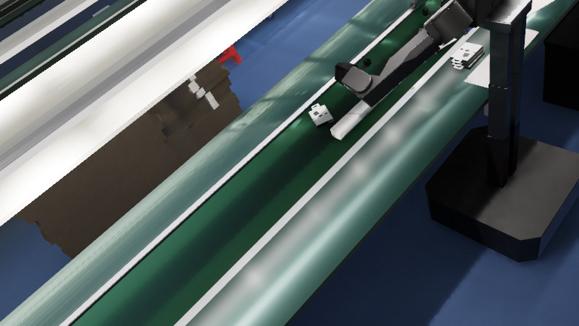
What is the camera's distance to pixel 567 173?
81.37 inches

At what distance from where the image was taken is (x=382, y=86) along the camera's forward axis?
1.577 m

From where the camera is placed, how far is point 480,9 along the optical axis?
1479 millimetres

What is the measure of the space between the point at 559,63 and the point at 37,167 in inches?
105.18

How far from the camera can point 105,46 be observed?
1.445m

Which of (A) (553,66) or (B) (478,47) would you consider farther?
(A) (553,66)

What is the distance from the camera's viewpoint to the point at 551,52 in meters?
2.417

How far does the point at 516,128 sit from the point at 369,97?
2.680 feet

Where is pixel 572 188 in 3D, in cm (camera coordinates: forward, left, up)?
(200.7, -136.4, -12.2)

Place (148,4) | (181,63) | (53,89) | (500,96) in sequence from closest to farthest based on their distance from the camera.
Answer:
(181,63)
(53,89)
(148,4)
(500,96)

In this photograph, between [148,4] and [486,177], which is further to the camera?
[486,177]

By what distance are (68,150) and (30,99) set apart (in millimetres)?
443

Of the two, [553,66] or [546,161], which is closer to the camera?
[546,161]

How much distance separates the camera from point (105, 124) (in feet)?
3.546

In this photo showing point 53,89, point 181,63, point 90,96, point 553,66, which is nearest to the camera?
point 90,96

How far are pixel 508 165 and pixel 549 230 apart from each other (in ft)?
1.179

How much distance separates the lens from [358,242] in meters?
1.606

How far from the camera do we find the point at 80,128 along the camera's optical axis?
1.113 metres

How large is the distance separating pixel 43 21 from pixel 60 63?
143mm

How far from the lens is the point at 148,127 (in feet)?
9.395

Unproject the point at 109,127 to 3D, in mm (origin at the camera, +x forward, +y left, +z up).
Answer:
(1067, 460, 92)

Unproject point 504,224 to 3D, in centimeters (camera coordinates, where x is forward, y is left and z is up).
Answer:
(199.8, -103.3, -29.5)

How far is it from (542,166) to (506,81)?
2.392 ft
